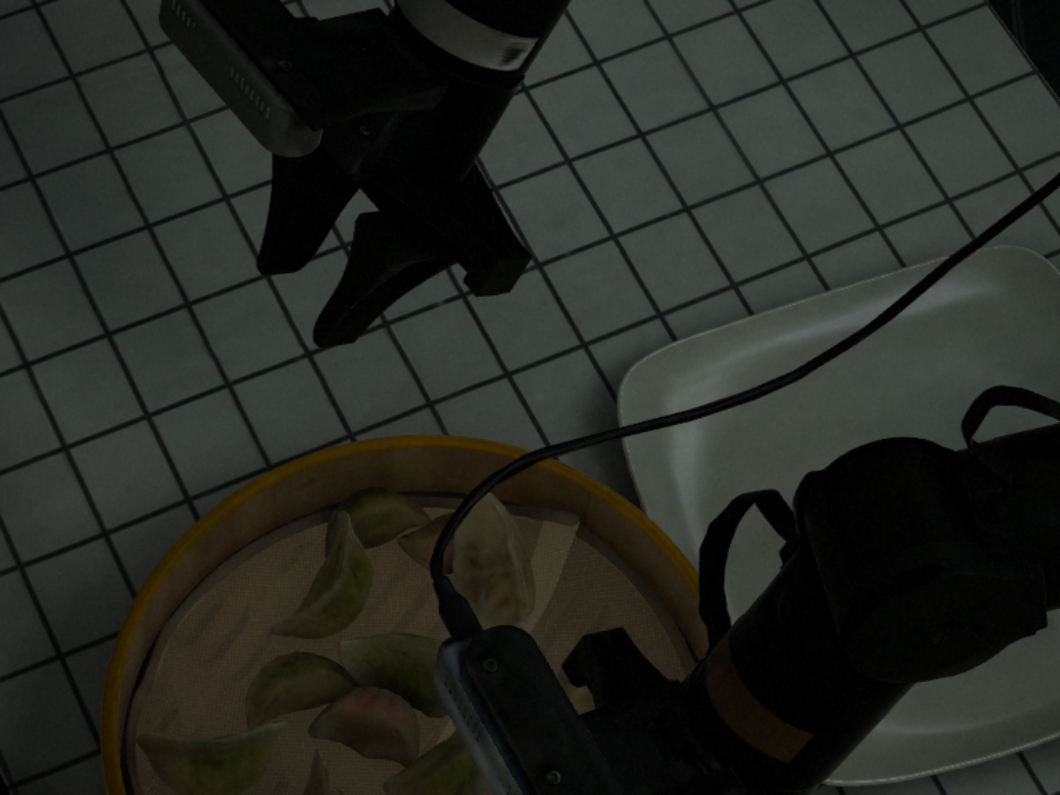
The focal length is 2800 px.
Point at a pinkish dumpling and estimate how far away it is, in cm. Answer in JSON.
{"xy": [367, 708], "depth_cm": 114.4}
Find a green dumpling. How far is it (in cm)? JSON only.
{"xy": [216, 758], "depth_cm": 111.8}
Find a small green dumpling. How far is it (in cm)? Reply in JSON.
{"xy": [280, 697], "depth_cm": 115.1}
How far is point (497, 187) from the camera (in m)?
1.33
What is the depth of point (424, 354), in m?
1.28
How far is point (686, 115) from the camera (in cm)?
136.0
